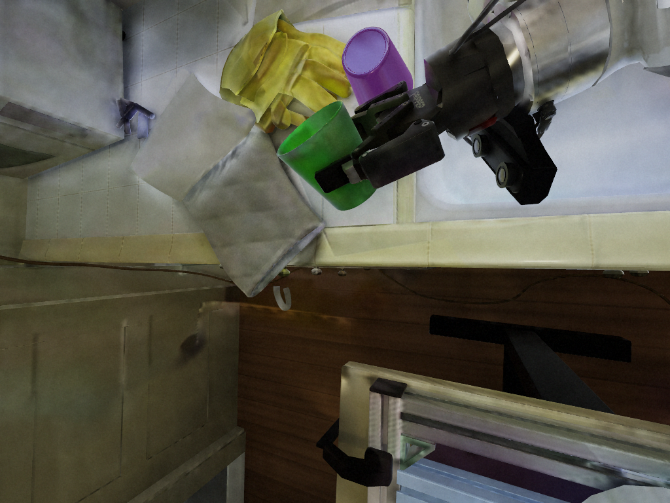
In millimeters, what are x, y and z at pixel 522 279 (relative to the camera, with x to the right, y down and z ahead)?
(700, 106, 1111)

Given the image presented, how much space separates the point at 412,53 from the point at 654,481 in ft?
1.697

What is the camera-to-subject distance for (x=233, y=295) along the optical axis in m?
1.635

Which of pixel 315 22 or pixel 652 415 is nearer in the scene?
pixel 315 22

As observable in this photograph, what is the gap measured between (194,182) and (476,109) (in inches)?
17.29

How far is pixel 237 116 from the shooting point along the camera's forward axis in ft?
1.524

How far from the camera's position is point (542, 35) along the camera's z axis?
197mm

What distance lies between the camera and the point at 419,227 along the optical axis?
1.231 ft

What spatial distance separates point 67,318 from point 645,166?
1.459m

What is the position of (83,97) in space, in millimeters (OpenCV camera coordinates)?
(-473, -290, 559)

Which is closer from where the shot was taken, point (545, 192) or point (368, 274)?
point (545, 192)

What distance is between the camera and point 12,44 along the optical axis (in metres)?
0.476

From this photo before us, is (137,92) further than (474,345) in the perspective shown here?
No

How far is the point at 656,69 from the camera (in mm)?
192

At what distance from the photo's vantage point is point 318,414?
57.12 inches

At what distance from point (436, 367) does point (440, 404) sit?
39.47 inches

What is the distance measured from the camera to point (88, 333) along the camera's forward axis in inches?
40.01
